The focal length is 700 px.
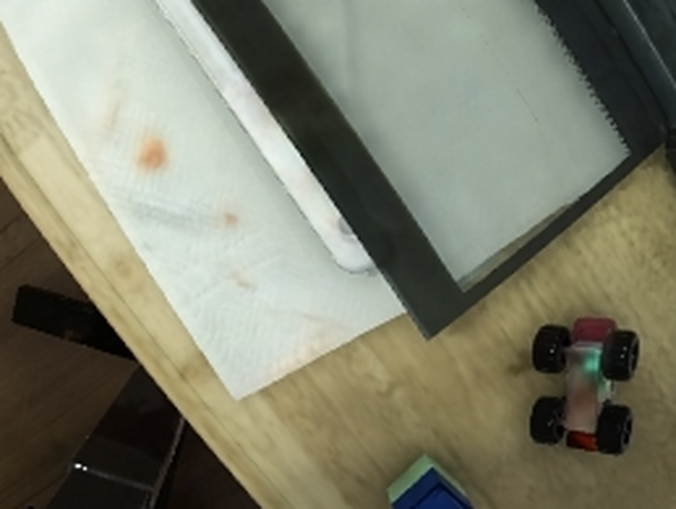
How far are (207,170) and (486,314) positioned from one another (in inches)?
6.76

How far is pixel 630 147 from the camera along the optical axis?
34.6 centimetres

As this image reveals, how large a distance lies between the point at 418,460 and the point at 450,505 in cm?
4.5

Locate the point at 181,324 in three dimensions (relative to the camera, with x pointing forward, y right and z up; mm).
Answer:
(372, -85, -39)

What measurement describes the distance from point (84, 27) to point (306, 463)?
0.272 meters

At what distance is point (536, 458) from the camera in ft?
1.309

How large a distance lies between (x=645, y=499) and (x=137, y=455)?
492mm

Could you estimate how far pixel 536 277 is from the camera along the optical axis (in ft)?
1.262

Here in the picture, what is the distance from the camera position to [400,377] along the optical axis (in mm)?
386

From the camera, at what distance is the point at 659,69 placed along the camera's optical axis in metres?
0.330

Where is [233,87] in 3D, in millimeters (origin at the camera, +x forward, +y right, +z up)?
(332, -50, 81)

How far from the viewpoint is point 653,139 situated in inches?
13.75

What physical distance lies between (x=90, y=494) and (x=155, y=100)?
0.395m

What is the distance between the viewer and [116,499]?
0.587 metres

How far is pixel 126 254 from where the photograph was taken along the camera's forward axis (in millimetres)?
365

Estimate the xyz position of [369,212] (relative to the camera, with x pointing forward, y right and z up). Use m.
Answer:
(0.314, 0.014, 0.019)

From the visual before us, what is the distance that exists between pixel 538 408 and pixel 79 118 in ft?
0.973

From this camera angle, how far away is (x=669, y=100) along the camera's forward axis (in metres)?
0.337
